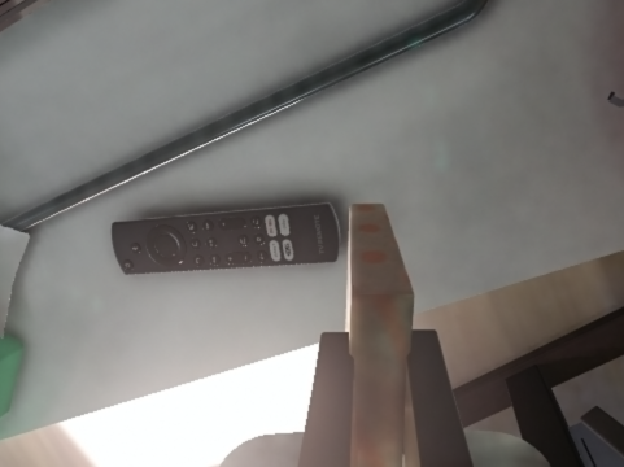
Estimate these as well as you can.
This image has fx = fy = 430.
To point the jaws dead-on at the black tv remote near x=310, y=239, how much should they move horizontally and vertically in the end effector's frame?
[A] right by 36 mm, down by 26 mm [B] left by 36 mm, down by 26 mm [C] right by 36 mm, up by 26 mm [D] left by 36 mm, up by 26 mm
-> B
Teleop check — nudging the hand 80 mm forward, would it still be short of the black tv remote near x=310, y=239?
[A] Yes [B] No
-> A
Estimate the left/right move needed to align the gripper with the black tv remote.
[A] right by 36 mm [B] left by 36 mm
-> B
